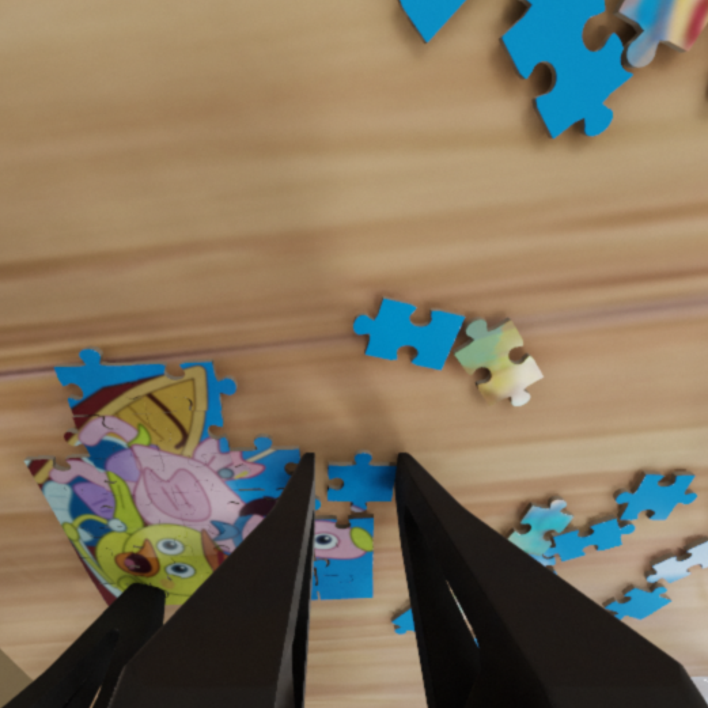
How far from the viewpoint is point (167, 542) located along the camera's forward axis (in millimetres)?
131

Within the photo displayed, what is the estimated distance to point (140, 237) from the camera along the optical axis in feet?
0.285

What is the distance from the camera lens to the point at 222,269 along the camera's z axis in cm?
9.2

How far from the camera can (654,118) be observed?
8.5 cm

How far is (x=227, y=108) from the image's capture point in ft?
0.254

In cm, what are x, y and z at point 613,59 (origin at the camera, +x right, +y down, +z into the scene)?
(4.4, -5.1, 7.8)

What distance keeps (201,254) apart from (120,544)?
10.6cm

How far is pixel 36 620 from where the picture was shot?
0.153 m

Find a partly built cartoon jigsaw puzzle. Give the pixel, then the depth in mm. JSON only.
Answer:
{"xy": [161, 493], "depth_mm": 121}

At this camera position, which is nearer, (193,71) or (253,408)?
(193,71)

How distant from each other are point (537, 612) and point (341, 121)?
0.088 metres

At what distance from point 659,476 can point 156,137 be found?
160 millimetres

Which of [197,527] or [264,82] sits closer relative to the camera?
[264,82]

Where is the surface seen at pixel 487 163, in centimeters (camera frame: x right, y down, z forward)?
(2.6, -3.8, 8.6)

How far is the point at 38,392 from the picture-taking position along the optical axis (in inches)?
4.06

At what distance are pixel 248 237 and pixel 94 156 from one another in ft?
0.107

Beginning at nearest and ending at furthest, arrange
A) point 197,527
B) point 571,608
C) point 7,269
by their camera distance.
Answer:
point 571,608
point 7,269
point 197,527

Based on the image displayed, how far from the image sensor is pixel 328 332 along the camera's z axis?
0.102 metres
